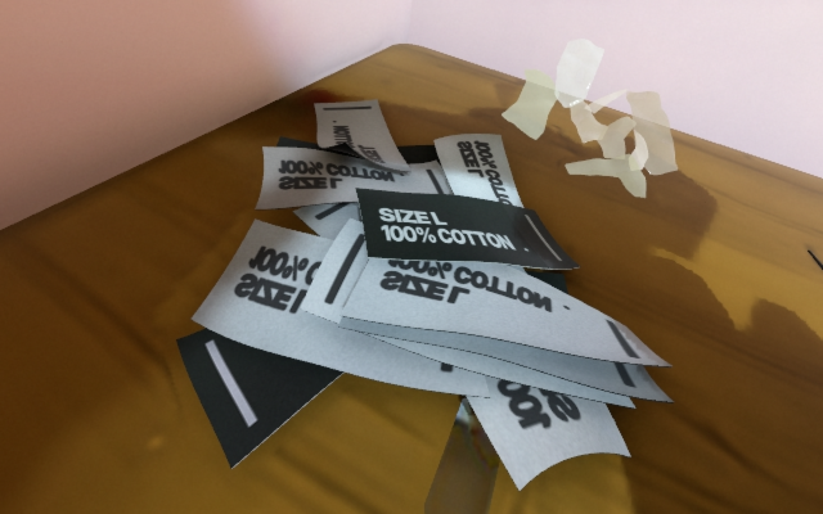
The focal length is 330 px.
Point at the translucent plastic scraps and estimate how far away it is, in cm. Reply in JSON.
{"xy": [538, 94], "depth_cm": 23.5}
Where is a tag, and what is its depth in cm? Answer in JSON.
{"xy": [343, 134], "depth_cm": 19.1}
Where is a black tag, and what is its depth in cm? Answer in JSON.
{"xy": [495, 239], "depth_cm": 12.6}
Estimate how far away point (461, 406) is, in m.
0.10
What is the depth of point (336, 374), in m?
0.10
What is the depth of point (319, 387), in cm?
9.8
